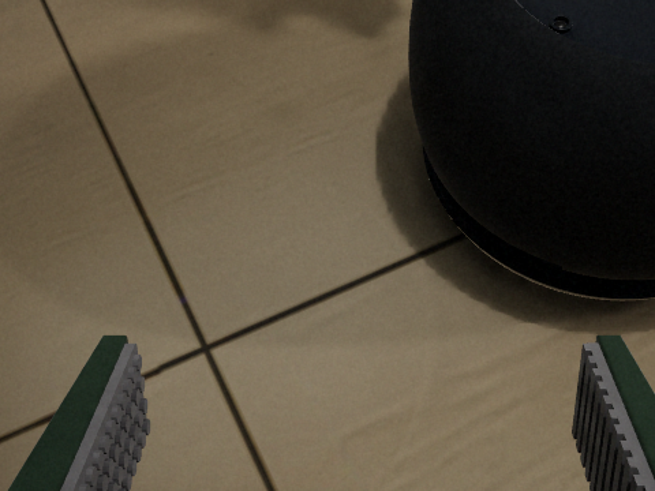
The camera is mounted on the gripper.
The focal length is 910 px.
Q: How much distance separates the camera from the spot at column 317, row 11?
a: 67.2 centimetres b: 45.2 centimetres
A: b
Q: How much distance separates the camera from the spot at column 25, row 53?
a: 44.2 centimetres b: 86.6 centimetres
A: a
Q: How much distance separates the camera from the spot at column 197, row 75?
a: 10.8 centimetres b: 21.6 centimetres c: 43.1 centimetres d: 5.4 centimetres
A: c
Q: How much distance separates the camera from the spot at column 612, row 288?
a: 35.9 centimetres b: 20.2 centimetres c: 63.6 centimetres
A: a
Q: How much distance separates the camera from the spot at column 381, row 353?
a: 34.9 centimetres b: 136.5 centimetres c: 269.8 centimetres d: 69.0 centimetres
A: a
Q: How much distance separates the camera from the spot at column 457, row 57?
a: 11.2 centimetres b: 18.1 centimetres c: 29.1 centimetres
A: c
Q: what is distance of the spot at column 375, row 248 to the camera
a: 25.4 centimetres b: 37.5 centimetres
A: b
Q: Let me check the distance from the spot at column 381, row 353 to the spot at column 25, row 53.
a: 23.1 centimetres b: 5.3 centimetres c: 2.5 centimetres d: 11.1 centimetres
A: a
